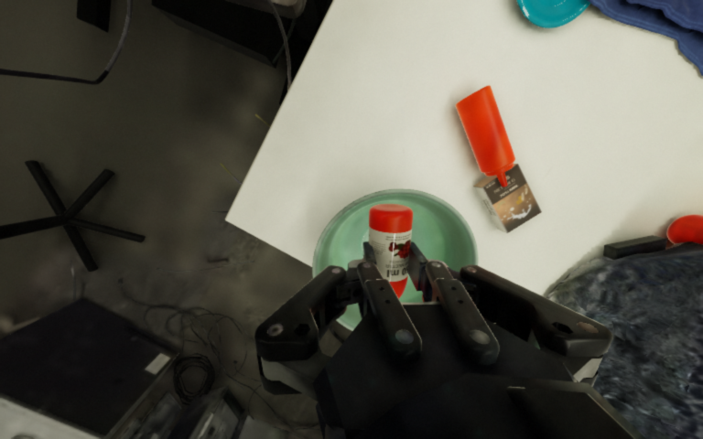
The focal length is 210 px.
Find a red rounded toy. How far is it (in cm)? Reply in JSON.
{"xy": [683, 232], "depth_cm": 28.3}
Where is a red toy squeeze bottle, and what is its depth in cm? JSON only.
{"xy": [489, 140], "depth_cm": 23.0}
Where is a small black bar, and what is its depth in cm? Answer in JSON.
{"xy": [613, 249], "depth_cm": 29.4}
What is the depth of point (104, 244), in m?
1.096
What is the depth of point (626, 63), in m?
0.245
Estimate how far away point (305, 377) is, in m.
0.071
